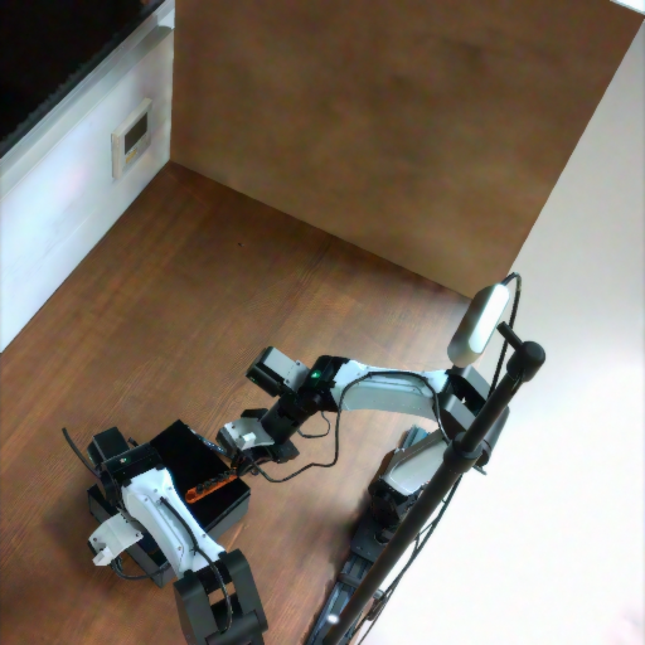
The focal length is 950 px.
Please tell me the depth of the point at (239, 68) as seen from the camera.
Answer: Around 182 cm.
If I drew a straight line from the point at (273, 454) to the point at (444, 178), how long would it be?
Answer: Around 64 cm.
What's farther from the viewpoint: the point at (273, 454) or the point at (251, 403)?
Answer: The point at (251, 403).
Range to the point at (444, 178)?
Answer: Around 181 cm.
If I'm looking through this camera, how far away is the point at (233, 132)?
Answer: Around 197 cm.
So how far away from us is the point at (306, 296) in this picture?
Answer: Around 196 cm.
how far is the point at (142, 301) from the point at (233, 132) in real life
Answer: Around 40 cm.
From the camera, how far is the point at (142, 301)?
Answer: Around 189 cm.
